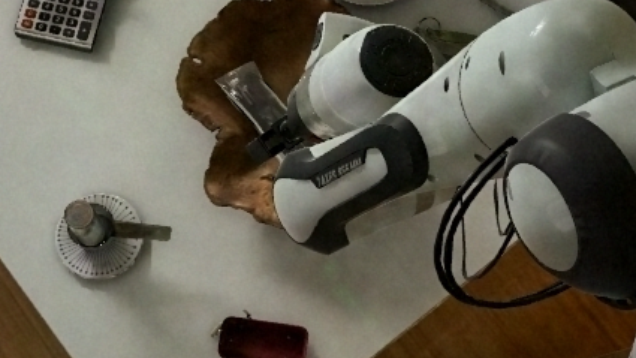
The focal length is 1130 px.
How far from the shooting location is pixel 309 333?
1315 millimetres

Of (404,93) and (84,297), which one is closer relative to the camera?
(404,93)

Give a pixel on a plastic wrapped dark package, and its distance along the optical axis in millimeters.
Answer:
(247,93), 1346 millimeters

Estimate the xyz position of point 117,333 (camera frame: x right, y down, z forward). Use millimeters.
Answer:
(-232, 179, 1309)

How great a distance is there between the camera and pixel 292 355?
1.28 meters

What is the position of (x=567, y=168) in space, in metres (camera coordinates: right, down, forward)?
(0.140, -0.006, 0.631)

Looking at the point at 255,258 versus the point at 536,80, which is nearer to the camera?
the point at 536,80

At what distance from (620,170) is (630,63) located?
116mm

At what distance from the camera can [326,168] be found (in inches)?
37.11

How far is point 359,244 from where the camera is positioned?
1.35 m

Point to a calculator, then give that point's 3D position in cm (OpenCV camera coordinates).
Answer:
(54, 2), at (-33.1, -22.2, 140.7)

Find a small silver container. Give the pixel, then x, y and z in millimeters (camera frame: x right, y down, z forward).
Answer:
(111, 225), at (-245, 55, 1335)

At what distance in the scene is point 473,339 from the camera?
2.06 meters

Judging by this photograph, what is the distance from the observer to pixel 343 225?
98.0 centimetres

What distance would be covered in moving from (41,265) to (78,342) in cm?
10.2

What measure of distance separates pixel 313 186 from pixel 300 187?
0.070ft

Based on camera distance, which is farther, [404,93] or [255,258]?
[255,258]

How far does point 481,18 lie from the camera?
1.44 m

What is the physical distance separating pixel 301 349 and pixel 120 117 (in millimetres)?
365

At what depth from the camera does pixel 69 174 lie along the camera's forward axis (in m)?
1.36
